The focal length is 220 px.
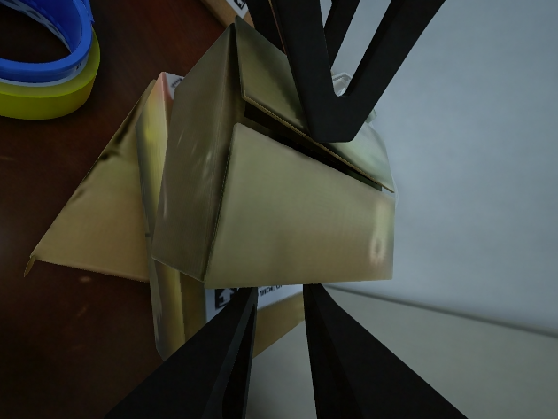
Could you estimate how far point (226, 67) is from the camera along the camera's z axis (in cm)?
7.0

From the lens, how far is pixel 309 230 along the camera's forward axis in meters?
0.080

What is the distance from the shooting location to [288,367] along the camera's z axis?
0.595 metres

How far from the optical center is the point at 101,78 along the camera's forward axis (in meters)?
0.192

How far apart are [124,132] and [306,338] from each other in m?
0.676

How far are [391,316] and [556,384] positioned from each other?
10.31 inches

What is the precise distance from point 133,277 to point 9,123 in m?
0.149

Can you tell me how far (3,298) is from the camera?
147 millimetres

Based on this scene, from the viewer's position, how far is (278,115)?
0.214ft

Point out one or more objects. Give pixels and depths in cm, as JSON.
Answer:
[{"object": "small open brown box", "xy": [243, 185], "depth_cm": 6.2}]

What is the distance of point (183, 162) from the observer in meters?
0.084

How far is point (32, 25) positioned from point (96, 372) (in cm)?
28.8

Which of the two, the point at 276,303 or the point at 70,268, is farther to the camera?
the point at 70,268

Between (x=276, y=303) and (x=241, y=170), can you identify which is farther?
(x=276, y=303)

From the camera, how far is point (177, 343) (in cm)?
11.8

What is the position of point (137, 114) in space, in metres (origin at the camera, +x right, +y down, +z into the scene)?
(-0.112, -0.076, 0.164)

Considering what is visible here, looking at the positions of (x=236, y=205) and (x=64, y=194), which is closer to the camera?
(x=236, y=205)

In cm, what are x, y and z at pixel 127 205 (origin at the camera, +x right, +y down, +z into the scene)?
(-11.3, -0.4, 15.8)
